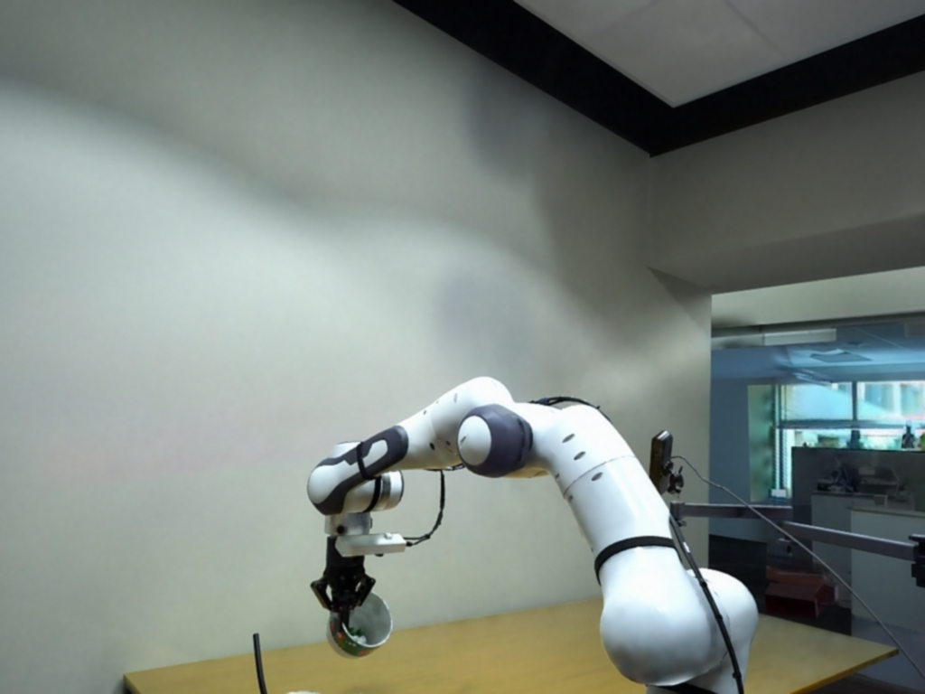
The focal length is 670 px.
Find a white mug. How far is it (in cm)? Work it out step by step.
Position in the image: (372, 613)
Edges: (329, 646), (390, 611)
Span in pixels = √((390 − 329)² + (646 − 611)²) = 70 px
True span ≈ 13.3 cm
Distance = focal length × true span / span in pixels = 670 × 13.3 / 70 = 127.3 cm
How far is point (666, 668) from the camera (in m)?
0.679
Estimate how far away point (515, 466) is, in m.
0.911
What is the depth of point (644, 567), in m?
0.750
